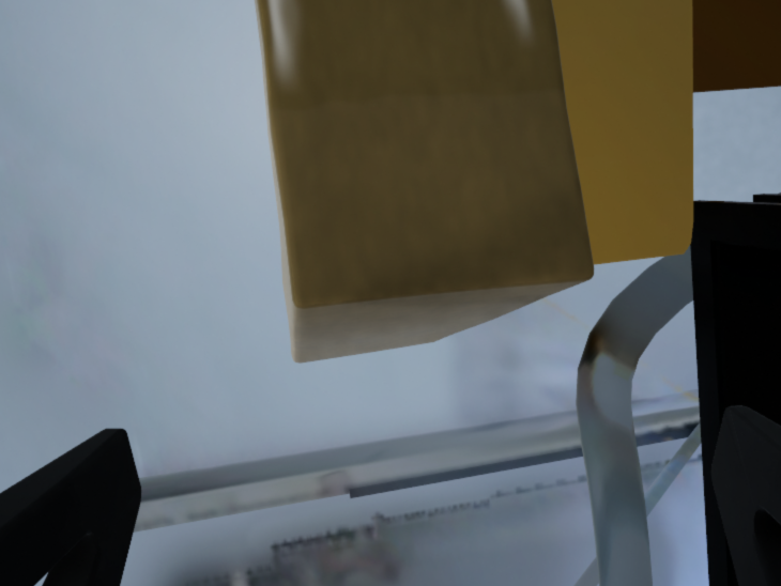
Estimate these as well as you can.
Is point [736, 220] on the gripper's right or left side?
right
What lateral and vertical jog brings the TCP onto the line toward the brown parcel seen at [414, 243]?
left 0.002 metres and up 0.011 metres
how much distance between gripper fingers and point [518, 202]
0.059 metres
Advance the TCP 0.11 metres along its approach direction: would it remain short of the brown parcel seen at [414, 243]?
no
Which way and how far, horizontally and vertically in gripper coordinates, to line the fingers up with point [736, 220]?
right 0.092 metres and down 0.018 metres
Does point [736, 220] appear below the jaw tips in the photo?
no
